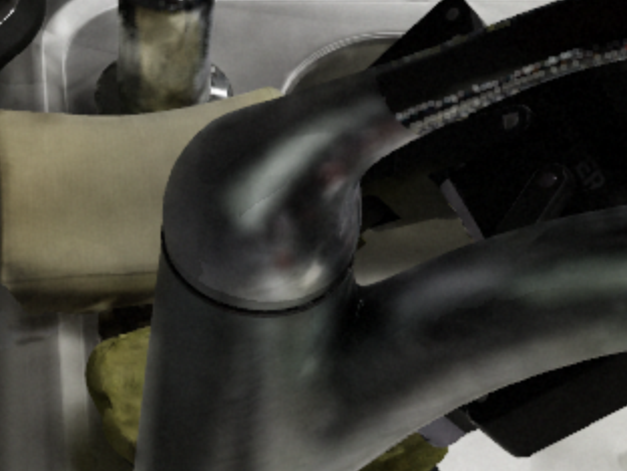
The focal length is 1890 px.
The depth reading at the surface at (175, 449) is 0.438m.
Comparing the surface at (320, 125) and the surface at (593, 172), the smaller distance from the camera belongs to the surface at (320, 125).
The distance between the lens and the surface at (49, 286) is 0.579m.
